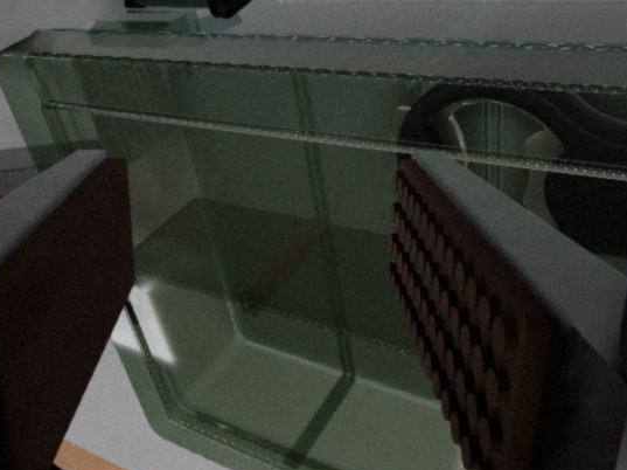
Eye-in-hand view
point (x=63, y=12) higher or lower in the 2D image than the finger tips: higher
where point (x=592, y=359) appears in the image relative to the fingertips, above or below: below
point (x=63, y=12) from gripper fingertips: 0.137 meters
